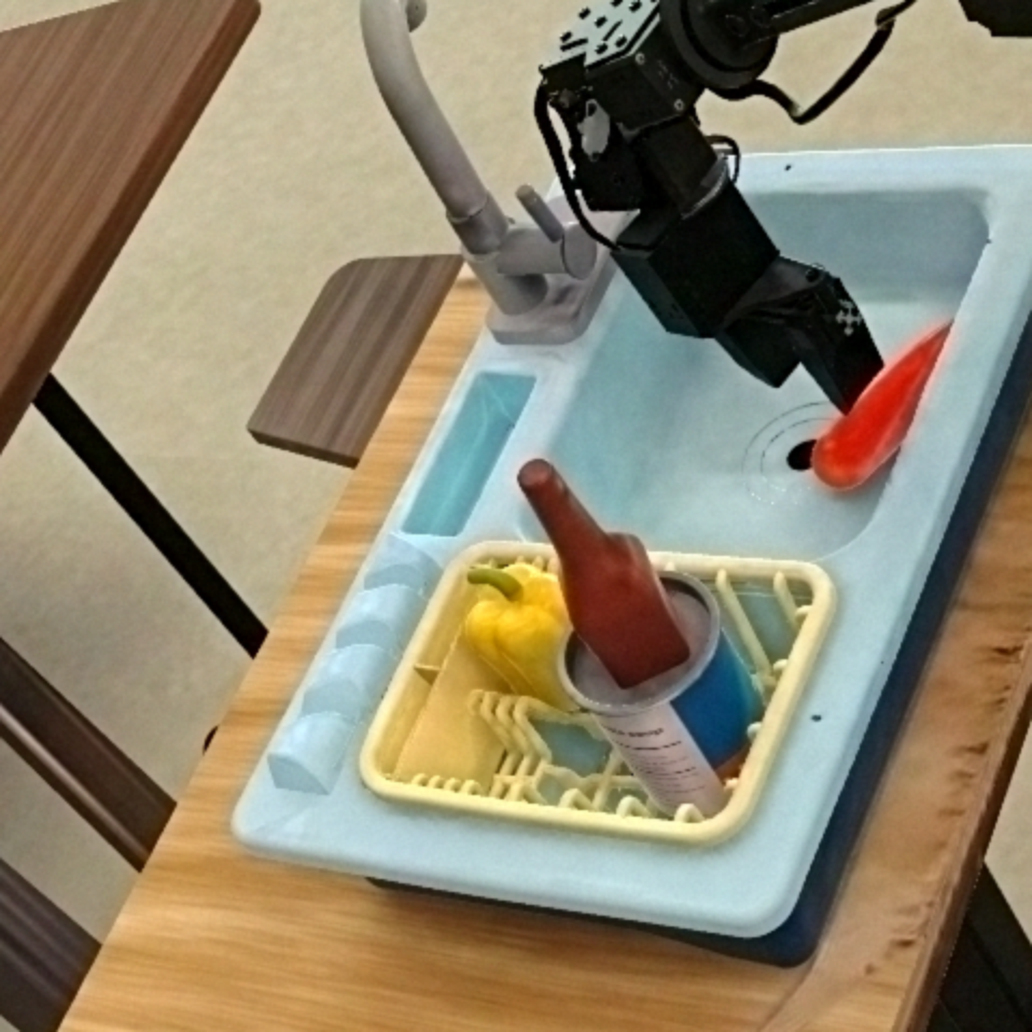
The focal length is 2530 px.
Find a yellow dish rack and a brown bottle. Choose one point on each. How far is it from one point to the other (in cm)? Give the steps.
Yellow dish rack: at (447, 701), depth ~ 103.9 cm
Brown bottle: at (625, 604), depth ~ 91.8 cm
Gap across the image ~ 7.7 cm
Depth gap = 103.9 - 91.8 = 12.1 cm
Straight-line distance = sqrt(gap across the image**2 + depth gap**2) = sqrt(7.7**2 + 12.1**2) = 14.3 cm
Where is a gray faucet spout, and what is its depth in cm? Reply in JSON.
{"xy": [436, 147], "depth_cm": 108.4}
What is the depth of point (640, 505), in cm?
114.4
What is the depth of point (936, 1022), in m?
1.704
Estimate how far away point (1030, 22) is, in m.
0.731
